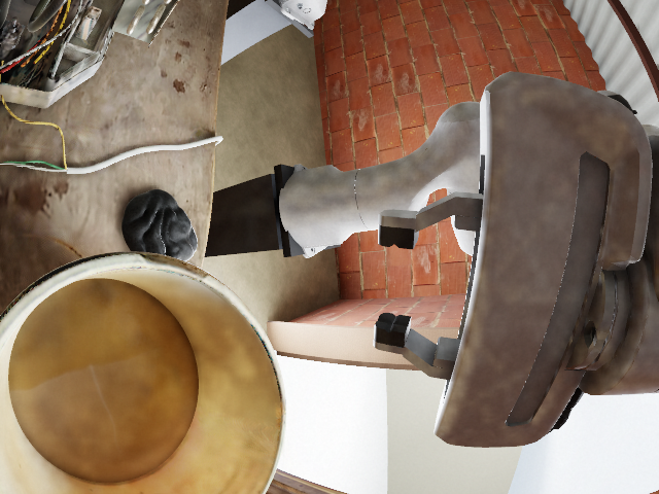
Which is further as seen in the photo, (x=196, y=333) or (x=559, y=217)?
(x=196, y=333)

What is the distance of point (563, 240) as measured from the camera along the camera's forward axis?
0.278ft

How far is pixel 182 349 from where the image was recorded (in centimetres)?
23.1

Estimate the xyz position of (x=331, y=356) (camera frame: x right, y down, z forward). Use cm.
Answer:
(0.8, 55.5, 136.4)

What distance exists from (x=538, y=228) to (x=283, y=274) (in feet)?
5.60

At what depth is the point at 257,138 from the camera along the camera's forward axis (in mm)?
1620

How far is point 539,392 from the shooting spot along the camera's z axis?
105 mm

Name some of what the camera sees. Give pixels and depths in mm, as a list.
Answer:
- white power cord (117, 159): 241 mm

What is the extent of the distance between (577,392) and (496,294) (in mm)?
98

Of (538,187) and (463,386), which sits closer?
(538,187)

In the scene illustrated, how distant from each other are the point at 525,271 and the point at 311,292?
6.387 feet

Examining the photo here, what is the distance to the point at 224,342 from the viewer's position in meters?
0.21

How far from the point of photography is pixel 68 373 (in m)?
0.13

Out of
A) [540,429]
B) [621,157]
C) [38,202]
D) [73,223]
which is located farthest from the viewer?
[73,223]

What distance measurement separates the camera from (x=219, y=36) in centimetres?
37.7

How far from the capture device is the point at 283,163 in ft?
6.04

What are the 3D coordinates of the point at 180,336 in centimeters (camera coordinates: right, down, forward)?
(-13.9, 8.3, 23.2)

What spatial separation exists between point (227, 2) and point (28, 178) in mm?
480
